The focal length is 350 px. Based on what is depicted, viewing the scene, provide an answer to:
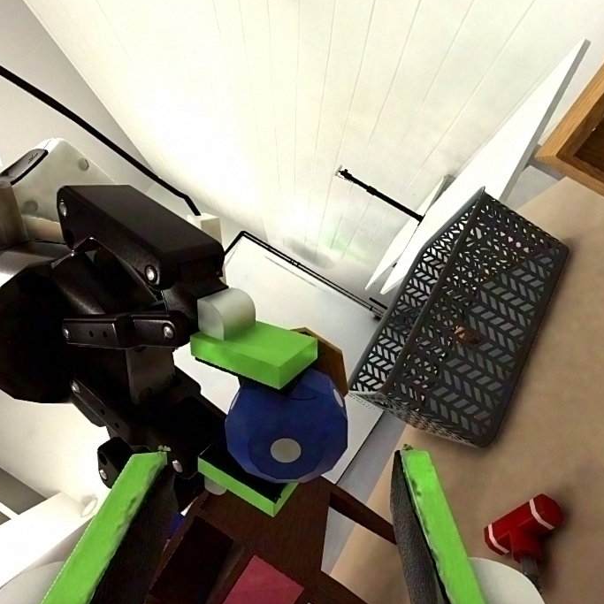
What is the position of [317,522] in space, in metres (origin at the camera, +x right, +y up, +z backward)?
(0.017, -0.234, -0.388)

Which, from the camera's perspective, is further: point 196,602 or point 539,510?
point 196,602

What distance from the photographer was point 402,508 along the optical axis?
0.083 m

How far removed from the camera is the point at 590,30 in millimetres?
1208

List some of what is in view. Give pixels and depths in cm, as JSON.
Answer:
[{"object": "red knob", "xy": [531, 519], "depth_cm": 26.2}, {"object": "blue knob", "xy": [317, 428], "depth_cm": 10.5}, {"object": "grey plastic basket", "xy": [458, 414], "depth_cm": 37.5}]

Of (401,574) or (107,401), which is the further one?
(401,574)

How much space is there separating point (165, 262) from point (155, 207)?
0.038 meters

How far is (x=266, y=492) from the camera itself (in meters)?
0.118

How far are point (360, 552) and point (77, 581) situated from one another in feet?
1.877

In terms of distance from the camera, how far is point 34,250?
0.163 metres

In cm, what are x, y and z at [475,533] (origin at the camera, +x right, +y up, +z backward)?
(15.9, -21.2, -33.2)

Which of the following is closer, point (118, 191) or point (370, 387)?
point (118, 191)

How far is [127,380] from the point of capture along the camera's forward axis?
143mm

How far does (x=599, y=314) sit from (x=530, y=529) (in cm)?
20.4

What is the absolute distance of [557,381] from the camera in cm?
33.5

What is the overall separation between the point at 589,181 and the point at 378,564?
48.3 centimetres

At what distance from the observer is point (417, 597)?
0.074 m

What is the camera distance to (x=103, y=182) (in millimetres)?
221
